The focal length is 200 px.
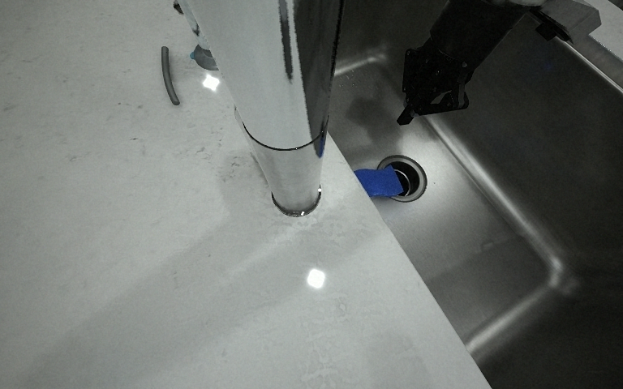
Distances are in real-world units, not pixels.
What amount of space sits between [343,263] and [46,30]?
1.479 ft

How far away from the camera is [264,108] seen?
0.062 metres

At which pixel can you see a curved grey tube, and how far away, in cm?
(170, 87), 22.4 cm

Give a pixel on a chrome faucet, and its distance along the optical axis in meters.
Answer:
(296, 190), 0.131 meters

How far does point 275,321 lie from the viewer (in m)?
0.163

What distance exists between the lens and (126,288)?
167 mm

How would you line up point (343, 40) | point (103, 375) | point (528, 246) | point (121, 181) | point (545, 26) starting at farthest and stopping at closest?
1. point (343, 40)
2. point (528, 246)
3. point (545, 26)
4. point (121, 181)
5. point (103, 375)

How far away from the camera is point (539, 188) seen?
1.332 feet

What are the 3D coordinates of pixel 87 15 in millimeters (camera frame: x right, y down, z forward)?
(-290, -231, 263)

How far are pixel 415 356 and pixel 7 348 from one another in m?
0.309

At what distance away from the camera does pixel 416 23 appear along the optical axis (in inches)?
18.95

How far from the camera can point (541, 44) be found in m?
0.325

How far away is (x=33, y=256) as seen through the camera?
0.172m

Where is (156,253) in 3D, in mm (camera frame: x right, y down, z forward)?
(-135, 51, 176)

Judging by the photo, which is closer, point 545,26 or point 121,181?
point 121,181

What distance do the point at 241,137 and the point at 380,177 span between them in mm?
323

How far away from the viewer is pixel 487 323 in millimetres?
379

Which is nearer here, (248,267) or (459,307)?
(248,267)

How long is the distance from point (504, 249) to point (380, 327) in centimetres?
43.6
